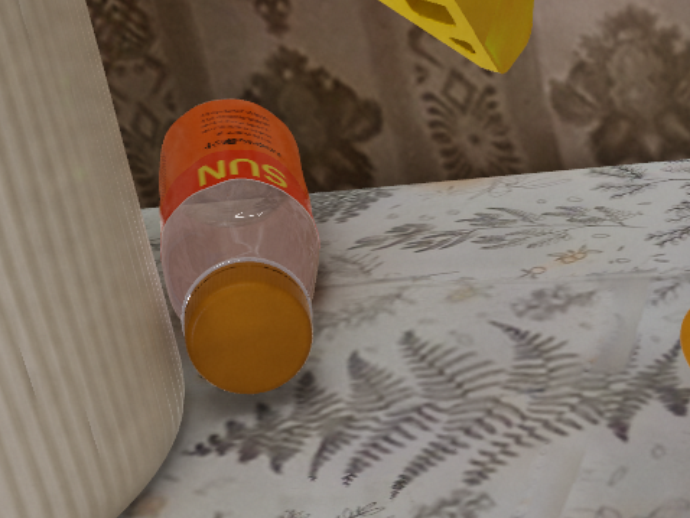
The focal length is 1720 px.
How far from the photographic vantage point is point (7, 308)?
1.516 ft

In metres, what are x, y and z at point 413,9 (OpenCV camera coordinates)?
(0.015, -0.054, 0.376)

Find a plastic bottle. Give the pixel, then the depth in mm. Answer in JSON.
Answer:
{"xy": [233, 155], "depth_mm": 609}

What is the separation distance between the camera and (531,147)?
698 mm

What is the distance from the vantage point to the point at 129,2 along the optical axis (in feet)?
2.371

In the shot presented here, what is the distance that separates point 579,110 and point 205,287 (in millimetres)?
212

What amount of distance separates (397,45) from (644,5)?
0.101 m

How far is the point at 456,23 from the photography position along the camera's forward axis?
1.215 feet

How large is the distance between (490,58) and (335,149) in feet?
1.136

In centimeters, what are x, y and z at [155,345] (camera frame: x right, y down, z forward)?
(-5.8, 2.7, 53.0)

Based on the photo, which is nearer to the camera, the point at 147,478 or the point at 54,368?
the point at 54,368

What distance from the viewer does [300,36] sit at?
70.6cm

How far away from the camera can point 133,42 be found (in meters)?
0.731

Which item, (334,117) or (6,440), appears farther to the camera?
(334,117)

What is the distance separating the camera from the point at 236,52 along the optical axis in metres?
0.718

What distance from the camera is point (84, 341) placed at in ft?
1.600

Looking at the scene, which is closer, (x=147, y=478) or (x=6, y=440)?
(x=6, y=440)

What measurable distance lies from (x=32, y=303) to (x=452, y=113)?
0.275 m
